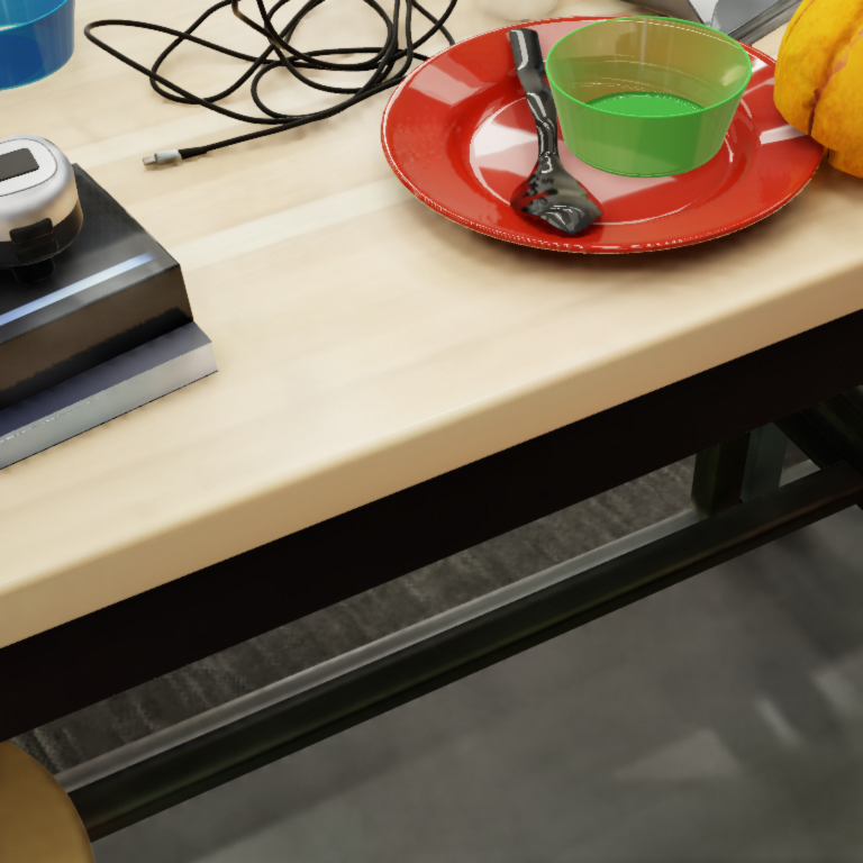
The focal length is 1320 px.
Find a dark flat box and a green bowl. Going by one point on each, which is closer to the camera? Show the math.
Dark flat box: at (65, 399), depth ≈ 63.6 cm
Green bowl: at (656, 71), depth ≈ 82.7 cm
Compare the depths: 63.6 < 82.7
Closer: dark flat box
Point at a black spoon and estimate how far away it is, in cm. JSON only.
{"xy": [566, 205], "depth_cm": 70.8}
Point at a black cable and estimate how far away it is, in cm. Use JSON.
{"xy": [372, 89], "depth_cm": 83.7}
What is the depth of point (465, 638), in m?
1.346
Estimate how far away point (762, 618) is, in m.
1.730
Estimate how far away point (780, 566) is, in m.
1.789
